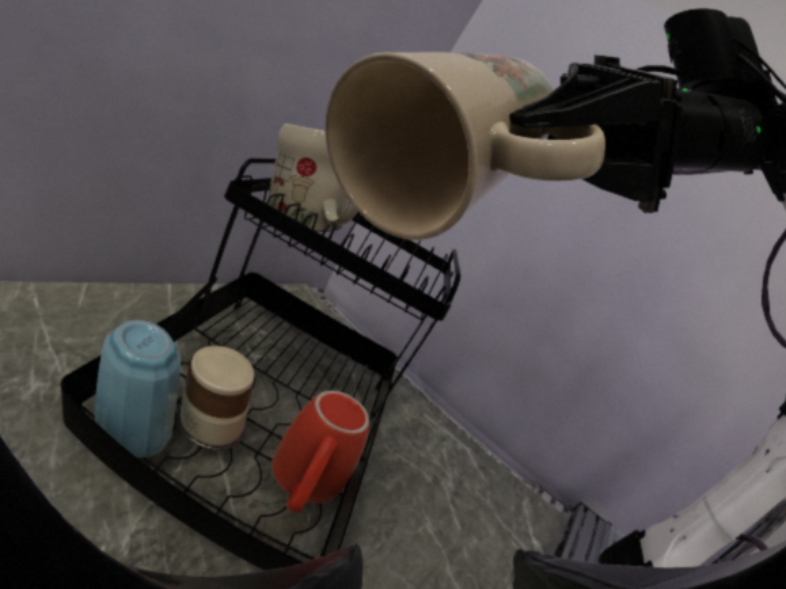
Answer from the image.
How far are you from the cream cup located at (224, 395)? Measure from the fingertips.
The cream cup located at (224, 395) is located 286 millimeters from the end effector's fingertips.
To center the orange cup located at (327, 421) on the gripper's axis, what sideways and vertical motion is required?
The sideways and vertical offset from the gripper's axis to the orange cup located at (327, 421) is 86 millimeters left and 89 millimeters down.
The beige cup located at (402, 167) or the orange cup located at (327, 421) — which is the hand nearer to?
For the beige cup located at (402, 167) versus the orange cup located at (327, 421), the item nearer the tool tip is the beige cup.
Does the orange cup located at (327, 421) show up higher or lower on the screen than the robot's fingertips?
The orange cup located at (327, 421) is higher in the image.
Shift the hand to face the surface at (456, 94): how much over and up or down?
The end effector points straight at the surface at (456, 94) after shifting 10 millimeters right and 135 millimeters up.
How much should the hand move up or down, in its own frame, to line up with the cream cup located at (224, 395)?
The up/down offset of the cream cup located at (224, 395) from the tool axis, in the gripper's own frame, is 68 millimeters down.
